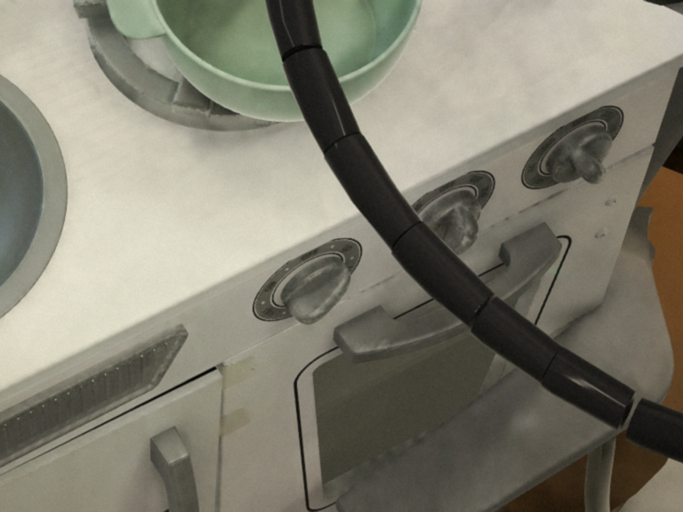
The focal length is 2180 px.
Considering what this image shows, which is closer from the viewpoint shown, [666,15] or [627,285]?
[666,15]

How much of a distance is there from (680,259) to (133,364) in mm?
705

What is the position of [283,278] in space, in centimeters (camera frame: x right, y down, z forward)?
(-2.7, 1.0, 99.8)

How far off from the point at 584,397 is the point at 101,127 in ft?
1.720

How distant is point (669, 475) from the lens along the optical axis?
75.89 inches

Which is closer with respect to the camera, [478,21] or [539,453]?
[478,21]

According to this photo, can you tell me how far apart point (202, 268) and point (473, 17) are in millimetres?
188

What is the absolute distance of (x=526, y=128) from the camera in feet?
3.295

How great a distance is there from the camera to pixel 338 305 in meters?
1.055

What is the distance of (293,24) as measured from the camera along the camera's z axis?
0.512m

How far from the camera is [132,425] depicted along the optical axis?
1025mm

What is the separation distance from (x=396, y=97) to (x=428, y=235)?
50.6 cm

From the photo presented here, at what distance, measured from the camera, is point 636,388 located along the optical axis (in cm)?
121.7

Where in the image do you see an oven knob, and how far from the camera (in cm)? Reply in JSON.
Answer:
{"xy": [312, 292], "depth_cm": 100.8}

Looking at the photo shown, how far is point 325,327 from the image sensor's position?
42.03 inches

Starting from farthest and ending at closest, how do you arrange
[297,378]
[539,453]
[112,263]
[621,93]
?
[539,453]
[297,378]
[621,93]
[112,263]

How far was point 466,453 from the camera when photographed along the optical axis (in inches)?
46.58

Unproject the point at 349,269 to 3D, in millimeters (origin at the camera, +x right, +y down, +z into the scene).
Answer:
(4, 7, 1030)
